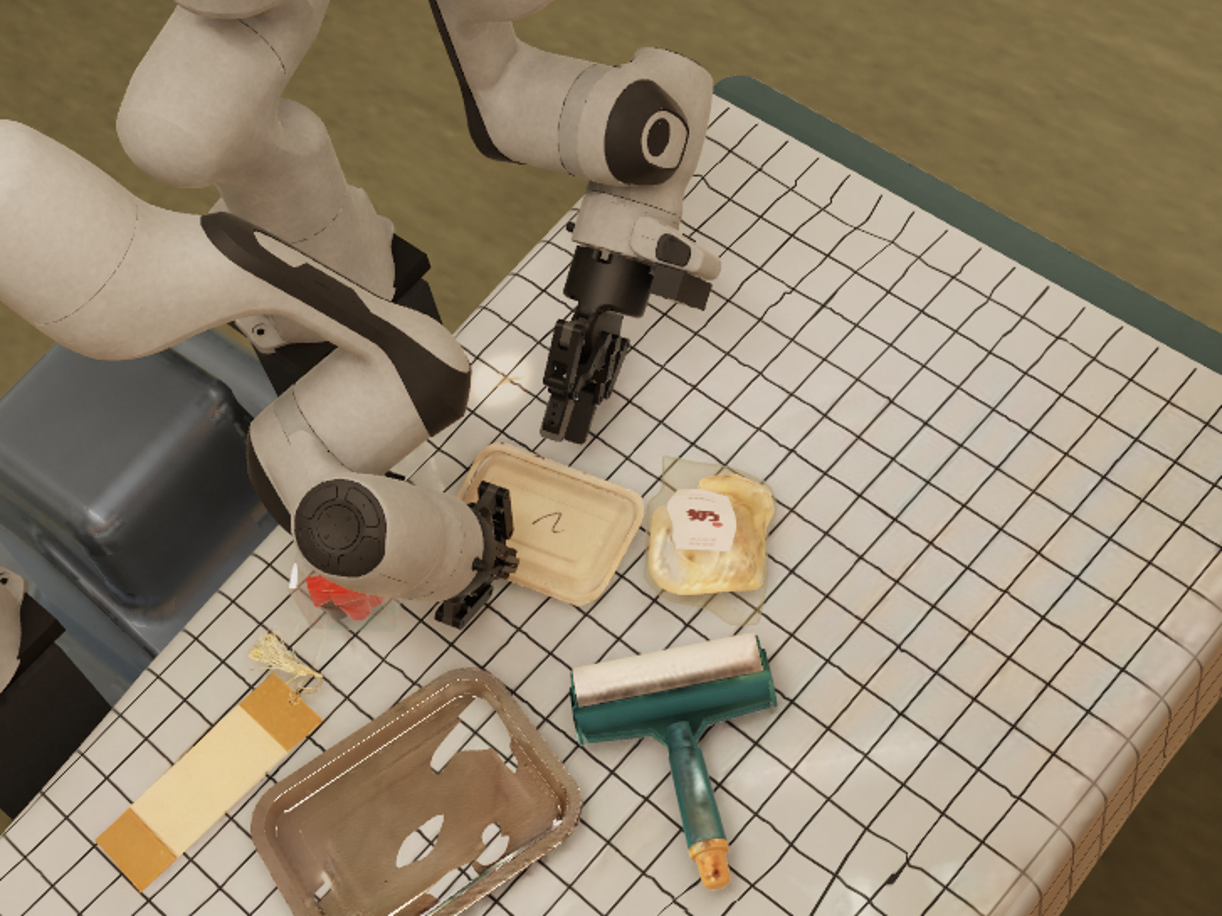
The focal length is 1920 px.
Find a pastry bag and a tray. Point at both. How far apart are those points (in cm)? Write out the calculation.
Pastry bag: pixel (701, 553), depth ≈ 163.6 cm
Tray: pixel (335, 804), depth ≈ 162.1 cm
Offset across the image ≈ 37.6 cm
Depth offset = 163.6 - 162.1 = 1.5 cm
Distance = sqrt(offset across the image^2 + depth offset^2) = sqrt(37.6^2 + 1.5^2) = 37.6 cm
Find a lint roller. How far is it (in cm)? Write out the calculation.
Position in the image: (617, 694)
Edges: (663, 650), (711, 890)
Size in the image = sqrt((711 - 663)^2 + (890 - 650)^2) = 245 px
Physical size ≈ 20.0 cm
Distance from the camera = focal length * physical size / size in the image = 1920 * 20.0 / 245 = 156.7 cm
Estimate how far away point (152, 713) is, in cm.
169.8
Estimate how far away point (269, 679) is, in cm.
169.4
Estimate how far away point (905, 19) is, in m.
2.911
